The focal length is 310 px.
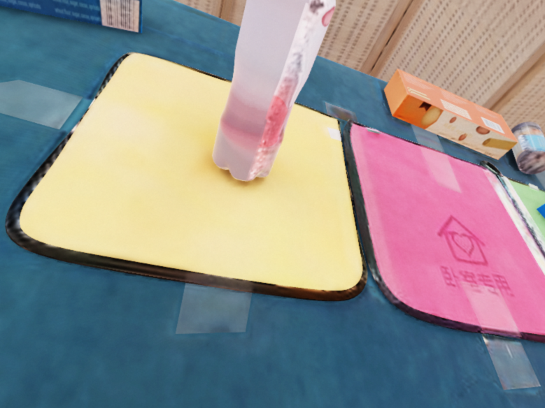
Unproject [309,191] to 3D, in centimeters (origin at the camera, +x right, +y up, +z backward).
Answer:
(4.2, 1.3, -34.8)

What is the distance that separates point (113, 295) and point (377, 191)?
30.8 cm

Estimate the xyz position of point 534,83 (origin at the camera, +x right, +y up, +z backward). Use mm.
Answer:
(931, 425, -1100)

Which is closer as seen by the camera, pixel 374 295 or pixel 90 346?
pixel 90 346

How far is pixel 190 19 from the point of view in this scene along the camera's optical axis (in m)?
0.518

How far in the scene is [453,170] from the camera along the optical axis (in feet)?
1.594

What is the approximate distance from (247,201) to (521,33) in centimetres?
114.2

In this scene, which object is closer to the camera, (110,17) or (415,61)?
(110,17)

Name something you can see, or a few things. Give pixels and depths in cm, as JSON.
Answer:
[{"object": "yellow mat", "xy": [146, 172], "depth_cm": 29.3}, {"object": "orange biscuit box", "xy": [404, 105], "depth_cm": 52.3}, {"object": "pink mat", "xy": [476, 246], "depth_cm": 38.3}, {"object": "jar", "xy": [532, 151], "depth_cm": 54.4}]

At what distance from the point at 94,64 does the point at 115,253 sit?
0.828 ft

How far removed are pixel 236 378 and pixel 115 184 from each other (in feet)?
0.614

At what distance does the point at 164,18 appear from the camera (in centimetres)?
49.2

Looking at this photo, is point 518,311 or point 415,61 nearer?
point 518,311

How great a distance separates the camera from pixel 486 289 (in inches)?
13.31

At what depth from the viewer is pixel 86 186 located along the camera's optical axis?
0.264m

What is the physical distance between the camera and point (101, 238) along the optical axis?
24.0 cm

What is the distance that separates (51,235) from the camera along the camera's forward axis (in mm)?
230

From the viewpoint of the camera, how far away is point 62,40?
0.381 metres
